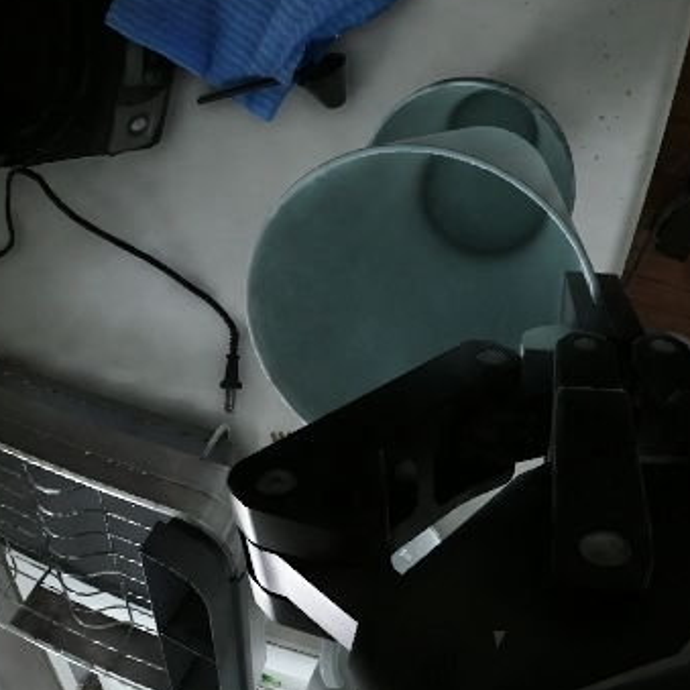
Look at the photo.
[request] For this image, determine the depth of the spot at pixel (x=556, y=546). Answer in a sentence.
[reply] The spot at pixel (x=556, y=546) has a depth from the camera of 71 millimeters.
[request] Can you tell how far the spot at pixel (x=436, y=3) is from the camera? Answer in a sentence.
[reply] In this image, the depth of the spot at pixel (x=436, y=3) is roughly 355 millimeters.
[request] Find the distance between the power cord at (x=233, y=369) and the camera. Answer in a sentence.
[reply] The range from the camera to the power cord at (x=233, y=369) is 505 millimeters.
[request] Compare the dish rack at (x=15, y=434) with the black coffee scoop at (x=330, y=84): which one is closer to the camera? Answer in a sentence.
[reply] Looking at the dish rack at (x=15, y=434) and the black coffee scoop at (x=330, y=84), what sits nearer the lens is the black coffee scoop.
